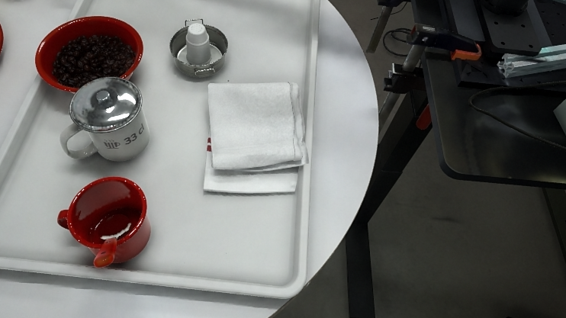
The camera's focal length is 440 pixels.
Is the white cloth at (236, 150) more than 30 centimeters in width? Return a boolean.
false
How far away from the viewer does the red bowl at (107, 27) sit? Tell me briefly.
From where the picture was taken, the red bowl at (107, 27) is about 74.9 centimeters away.
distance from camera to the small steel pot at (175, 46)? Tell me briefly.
The distance from the camera to the small steel pot at (175, 46) is 77.1 centimeters.
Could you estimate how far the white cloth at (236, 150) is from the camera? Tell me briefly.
The z-distance from the camera to the white cloth at (236, 150) is 64.9 centimeters.
